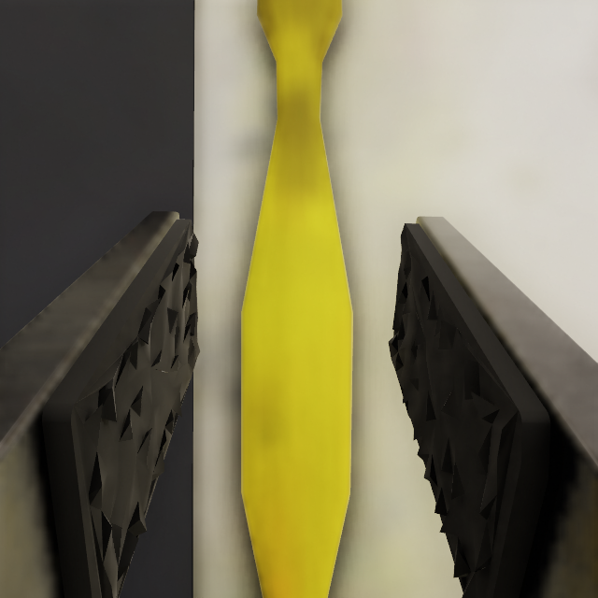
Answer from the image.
1. How much reach is still needed along the approach axis to get level with the surface at [297, 39]?
0.065 m.
2. Measure the sideways offset of the surface at [258, 398] from the jaws.
0.007 m to the left.
3. What's the spacing between the jaw tips and the yellow brush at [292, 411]?
0.031 m.
4. which direction should the robot hand go, and how much, to face the surface at [297, 39] straight on
0.000 m to the right; 0.036 m up.
5. My fingers need to get to the surface at [512, 109]. Left or right, up or down, forward or back, by how much each?
0.051 m to the right; 0.020 m up; 0.066 m forward.
